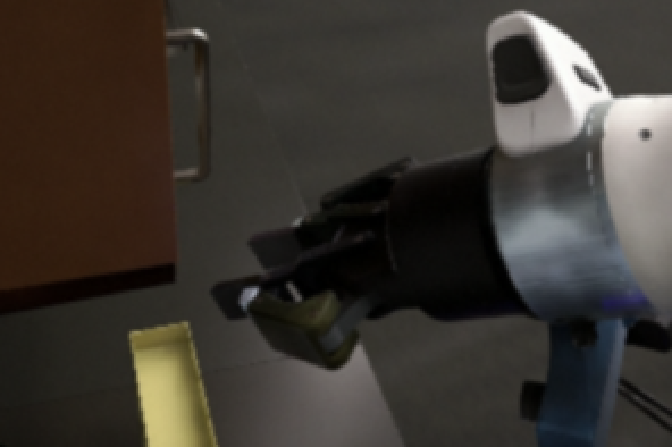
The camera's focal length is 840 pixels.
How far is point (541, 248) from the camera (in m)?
0.322
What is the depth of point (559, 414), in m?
0.352
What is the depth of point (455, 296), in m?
0.361
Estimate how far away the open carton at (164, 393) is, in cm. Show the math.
Physical size ≈ 6.7 cm
Edges: (136, 397), (201, 389)
Size in pixels = √((201 − 136)² + (397 − 389)²) = 65 px
Depth = focal length × physical size ÷ size in pixels = 840 × 6.7 ÷ 65 = 86.6 cm
